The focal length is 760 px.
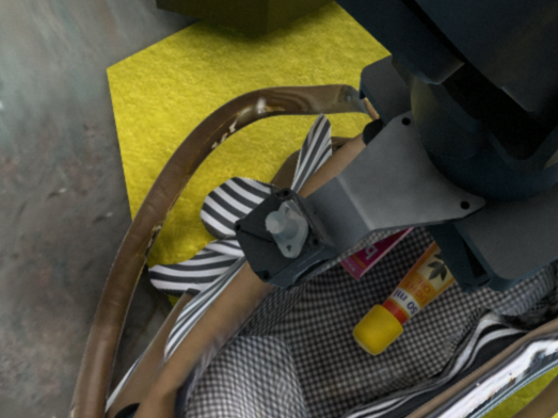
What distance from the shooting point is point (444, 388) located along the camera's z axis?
0.342 metres

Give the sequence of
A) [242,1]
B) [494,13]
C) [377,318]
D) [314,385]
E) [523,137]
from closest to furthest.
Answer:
[494,13] → [523,137] → [377,318] → [314,385] → [242,1]

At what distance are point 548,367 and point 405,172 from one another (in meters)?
0.120

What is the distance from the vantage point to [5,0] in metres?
0.630

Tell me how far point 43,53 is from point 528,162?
19.18 inches

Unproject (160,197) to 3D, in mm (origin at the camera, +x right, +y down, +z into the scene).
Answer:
(-81, -8, 525)

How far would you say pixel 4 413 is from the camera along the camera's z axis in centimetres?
52.3

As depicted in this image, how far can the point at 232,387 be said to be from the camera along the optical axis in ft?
1.294

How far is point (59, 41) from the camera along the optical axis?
621mm

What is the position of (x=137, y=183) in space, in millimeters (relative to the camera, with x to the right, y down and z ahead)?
(-107, -19, 579)

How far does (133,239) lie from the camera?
1.710 ft

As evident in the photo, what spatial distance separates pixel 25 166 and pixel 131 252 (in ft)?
0.413

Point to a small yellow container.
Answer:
[407,304]

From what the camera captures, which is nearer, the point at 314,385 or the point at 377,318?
the point at 377,318

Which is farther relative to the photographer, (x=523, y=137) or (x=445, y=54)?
(x=523, y=137)

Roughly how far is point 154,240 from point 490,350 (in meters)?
0.260

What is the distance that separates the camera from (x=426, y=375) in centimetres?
50.6

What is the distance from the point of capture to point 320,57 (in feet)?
2.046
